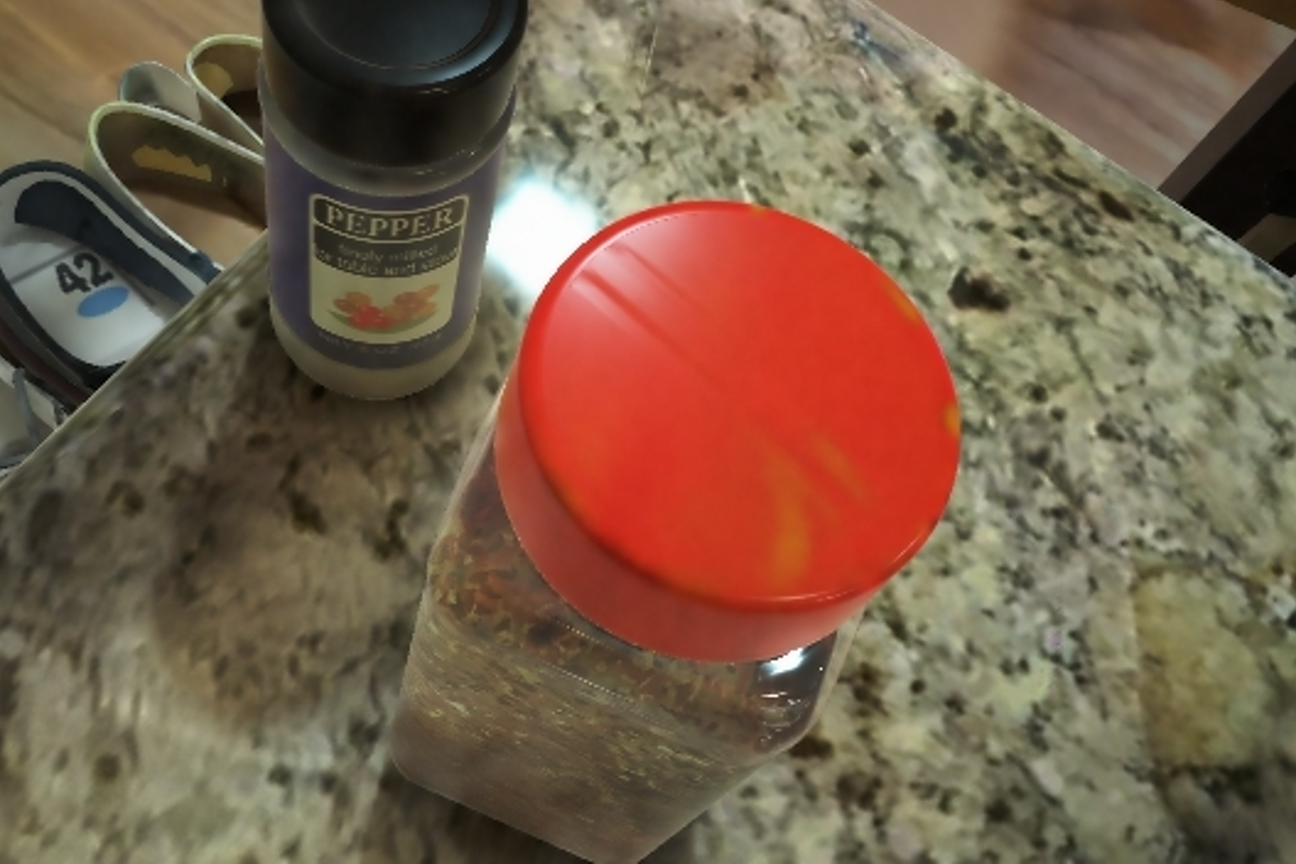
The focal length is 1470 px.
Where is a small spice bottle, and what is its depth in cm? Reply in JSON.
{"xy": [411, 308], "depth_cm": 29.5}
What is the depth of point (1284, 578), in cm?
34.9
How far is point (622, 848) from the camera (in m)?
0.272
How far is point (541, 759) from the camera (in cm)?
24.2
